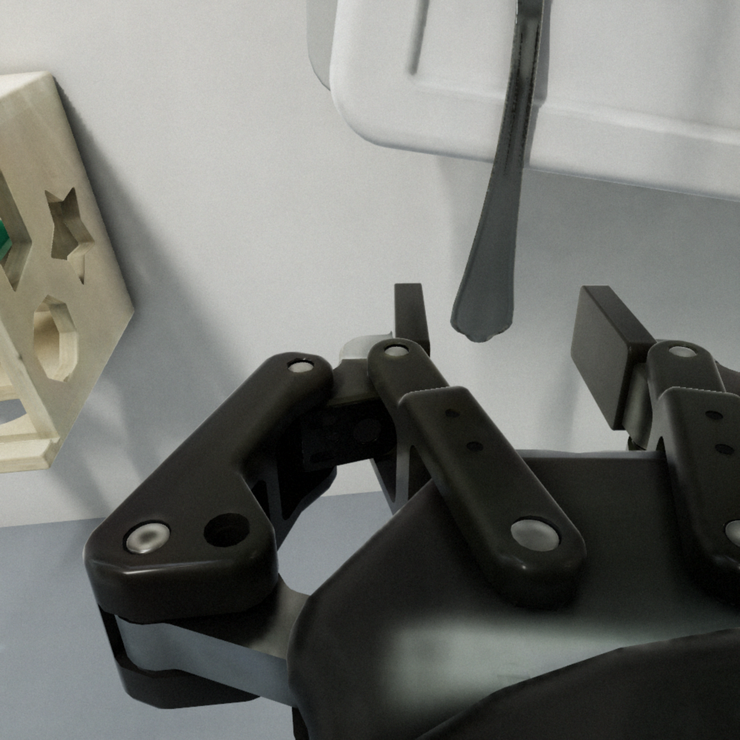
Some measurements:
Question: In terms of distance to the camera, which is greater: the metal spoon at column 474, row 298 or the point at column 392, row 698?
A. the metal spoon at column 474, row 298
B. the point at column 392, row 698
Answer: A

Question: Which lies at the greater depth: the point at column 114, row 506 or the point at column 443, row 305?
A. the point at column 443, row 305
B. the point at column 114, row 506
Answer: B

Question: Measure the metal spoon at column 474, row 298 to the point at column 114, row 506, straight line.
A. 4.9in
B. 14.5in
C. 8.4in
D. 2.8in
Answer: B

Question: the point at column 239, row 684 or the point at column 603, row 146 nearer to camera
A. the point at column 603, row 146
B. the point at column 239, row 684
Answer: B

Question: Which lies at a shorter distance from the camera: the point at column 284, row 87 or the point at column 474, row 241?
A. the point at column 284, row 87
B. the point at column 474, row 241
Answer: B

